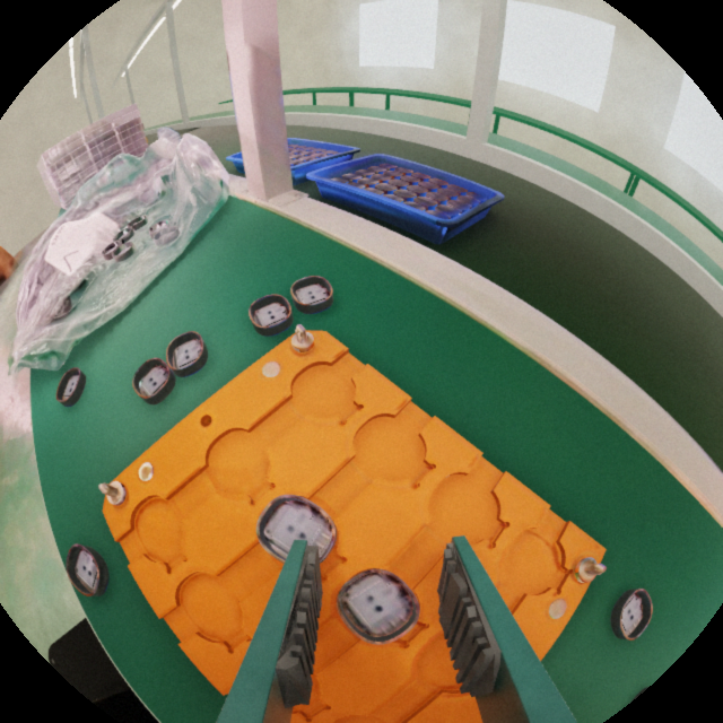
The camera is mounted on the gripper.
* **left or right from the jaws to the rounded component at [312, 289]:** left
* **the blue tray at [447, 229] left-right relation to gripper:** right
* **gripper advance to level with the upright post at [264, 179]:** 19.8 cm
* **fingertip line-up move for the upright post at [264, 179]:** 10.3 cm to the left, then 23.2 cm up
* **the clear plastic bag at [193, 186] horizontal side vs hand:** left
* **which closer to hand, point [435, 537] or point [519, 532]:** point [435, 537]
* **side offset from the jaws to point [407, 551]:** 1.1 cm to the right
* **lens-to-clear plastic bag at [193, 186] distance:** 21.8 cm
